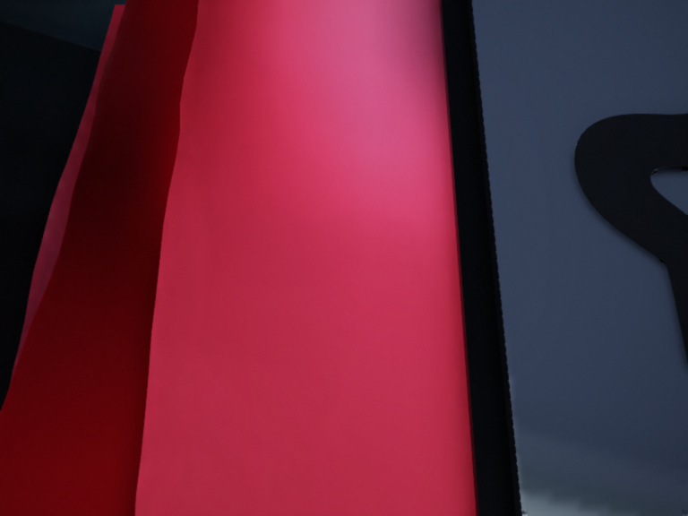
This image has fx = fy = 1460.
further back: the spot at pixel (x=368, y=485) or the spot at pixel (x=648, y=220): The spot at pixel (x=648, y=220)
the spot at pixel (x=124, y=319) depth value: 263 mm
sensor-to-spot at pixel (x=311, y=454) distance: 234 mm
